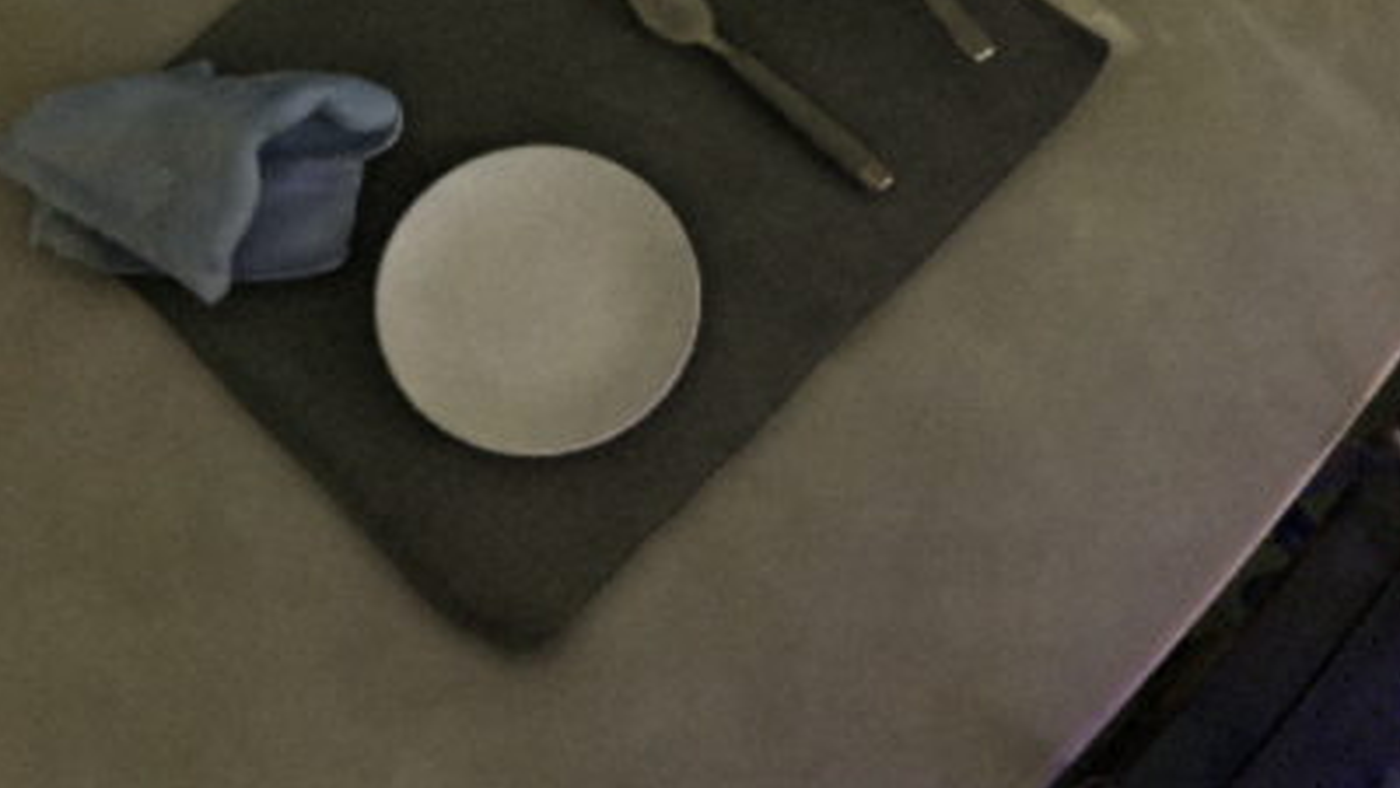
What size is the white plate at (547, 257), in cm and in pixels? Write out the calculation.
Real size ≈ 14.1 cm
Edge pixels: (375, 301), (699, 301)
Size in pixels = 699 - 375 = 324 px
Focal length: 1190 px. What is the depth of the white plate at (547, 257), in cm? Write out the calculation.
Depth = focal length · real size / size in pixels = 1190 · 14.1 / 324 = 51.8 cm
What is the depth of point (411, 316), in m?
0.501
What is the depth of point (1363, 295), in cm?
57.6
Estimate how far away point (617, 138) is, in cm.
54.2
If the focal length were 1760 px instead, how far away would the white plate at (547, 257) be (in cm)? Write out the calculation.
Depth = focal length · real size / size in pixels = 1760 · 14.1 / 324 = 76.6 cm
